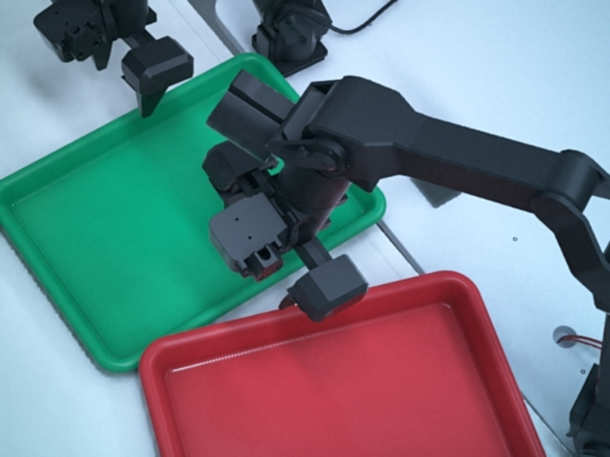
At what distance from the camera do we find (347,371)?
133.5cm

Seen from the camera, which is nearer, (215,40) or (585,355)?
(585,355)

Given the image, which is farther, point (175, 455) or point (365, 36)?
point (365, 36)

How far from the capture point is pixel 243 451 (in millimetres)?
1286

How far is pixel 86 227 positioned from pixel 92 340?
143 millimetres

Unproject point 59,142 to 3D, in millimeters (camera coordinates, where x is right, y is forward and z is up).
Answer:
(-261, 1458, 92)

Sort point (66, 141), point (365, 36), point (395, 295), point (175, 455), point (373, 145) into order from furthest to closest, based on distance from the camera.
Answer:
point (365, 36) → point (66, 141) → point (395, 295) → point (175, 455) → point (373, 145)

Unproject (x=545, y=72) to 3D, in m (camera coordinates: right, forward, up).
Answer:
(0.273, 1.559, 0.178)

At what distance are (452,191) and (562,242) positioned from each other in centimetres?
45.3

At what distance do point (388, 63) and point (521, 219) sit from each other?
243mm

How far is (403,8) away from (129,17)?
39.7 centimetres

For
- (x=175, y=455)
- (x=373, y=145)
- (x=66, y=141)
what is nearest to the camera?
(x=373, y=145)

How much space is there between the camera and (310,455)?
4.227 ft

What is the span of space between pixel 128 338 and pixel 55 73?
13.32 inches

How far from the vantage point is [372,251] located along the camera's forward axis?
1411 millimetres

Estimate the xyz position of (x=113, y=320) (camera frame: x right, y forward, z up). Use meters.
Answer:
(-0.189, 1.349, -0.090)

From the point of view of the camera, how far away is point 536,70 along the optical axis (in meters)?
1.56

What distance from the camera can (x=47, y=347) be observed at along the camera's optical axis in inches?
52.51

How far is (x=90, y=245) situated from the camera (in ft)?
4.56

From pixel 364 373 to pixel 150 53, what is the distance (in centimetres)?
37.2

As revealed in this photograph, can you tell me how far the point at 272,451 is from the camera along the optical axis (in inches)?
50.70

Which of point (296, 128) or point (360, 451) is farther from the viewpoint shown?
point (360, 451)

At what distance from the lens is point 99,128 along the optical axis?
143.6 centimetres
